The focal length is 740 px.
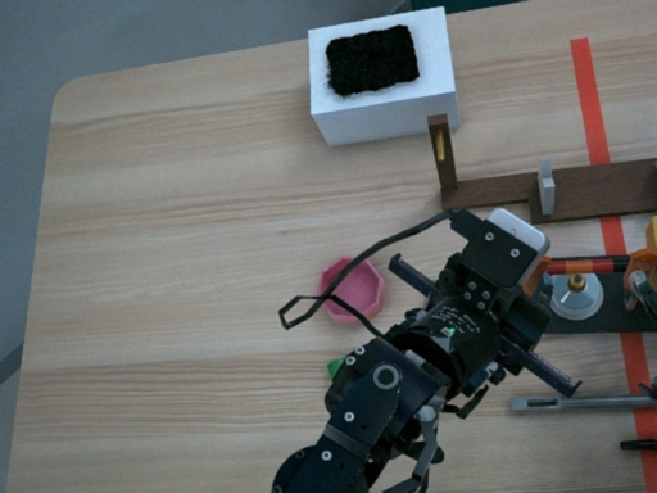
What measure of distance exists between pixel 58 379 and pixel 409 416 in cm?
53.1

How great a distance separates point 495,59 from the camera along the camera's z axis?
851 mm

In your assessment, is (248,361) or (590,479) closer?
(590,479)

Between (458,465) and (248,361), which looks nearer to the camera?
(458,465)

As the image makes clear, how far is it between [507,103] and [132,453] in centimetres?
55.9

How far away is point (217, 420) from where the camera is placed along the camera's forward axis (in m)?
0.774

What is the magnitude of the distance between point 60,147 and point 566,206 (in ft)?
2.051

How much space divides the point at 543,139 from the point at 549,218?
0.099 m

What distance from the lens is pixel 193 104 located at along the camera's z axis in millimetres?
927

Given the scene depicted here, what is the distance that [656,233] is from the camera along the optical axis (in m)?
0.633

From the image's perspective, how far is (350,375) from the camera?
0.460 metres

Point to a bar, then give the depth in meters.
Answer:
(634, 398), 0.678 meters

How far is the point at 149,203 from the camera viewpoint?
0.890m

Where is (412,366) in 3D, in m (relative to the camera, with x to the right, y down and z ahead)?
(0.053, 0.076, 0.466)

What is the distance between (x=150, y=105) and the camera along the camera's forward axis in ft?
3.089

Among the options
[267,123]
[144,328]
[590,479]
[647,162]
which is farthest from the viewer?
[267,123]

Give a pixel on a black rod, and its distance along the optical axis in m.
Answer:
(643,443), 0.665 m

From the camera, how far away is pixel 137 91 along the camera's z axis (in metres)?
0.955

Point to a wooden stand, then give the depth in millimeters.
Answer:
(565, 202), 761 millimeters

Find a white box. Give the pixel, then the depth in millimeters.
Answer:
(363, 122), 810 millimeters

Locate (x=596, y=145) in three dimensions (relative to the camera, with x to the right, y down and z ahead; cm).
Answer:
(28.5, -10.7, 78.6)
